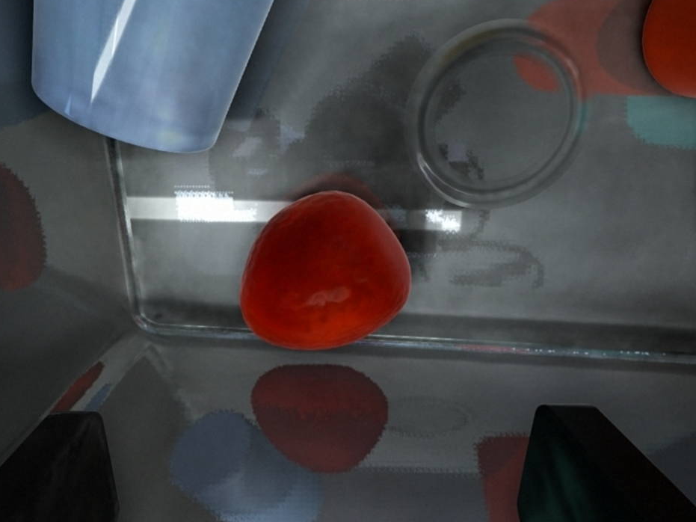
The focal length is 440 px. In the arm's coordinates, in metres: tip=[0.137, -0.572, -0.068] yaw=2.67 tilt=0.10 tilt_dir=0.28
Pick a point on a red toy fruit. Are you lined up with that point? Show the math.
Red toy fruit: at (350, 269)
Going straight down, the gripper lands at: (325, 339)
Offset right in the picture ≈ 0.006 m
Offset up in the picture ≈ 0.019 m
Picture right, in the arm's axes = (cos(yaw), sin(yaw)) = (cos(2.67), sin(2.67)) = (-0.891, 0.454)
Picture up, in the arm's axes = (-sin(yaw), cos(yaw)) = (-0.454, -0.891)
Move = offset right × picture right + offset up × picture up = 0.006 × (-0.891, 0.454) + 0.019 × (-0.454, -0.891) = (-0.014, -0.014) m
Target = tip + move = (0.137, -0.572) + (-0.014, -0.014) = (0.123, -0.586) m
Distance to move = √((-0.014)² + (-0.014)²) = 0.01980 m
Lined up (within 0.02 m)? 0.01980 < 0.02, so yes
